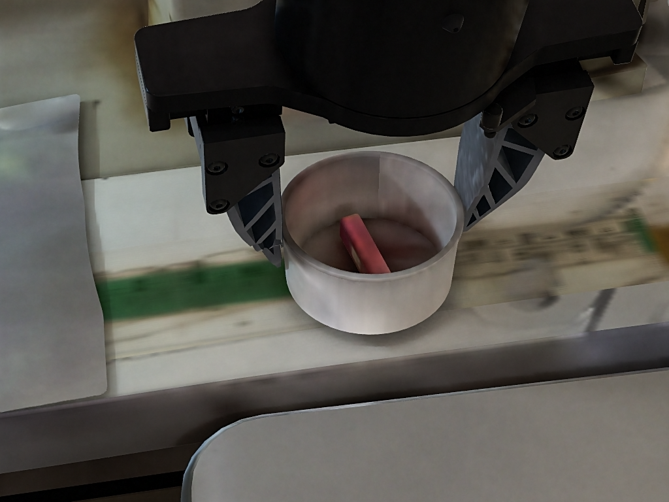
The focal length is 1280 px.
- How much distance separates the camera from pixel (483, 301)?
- 446 millimeters.
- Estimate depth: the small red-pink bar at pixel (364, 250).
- 435 millimeters.
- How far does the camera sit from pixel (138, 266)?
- 460 millimeters.
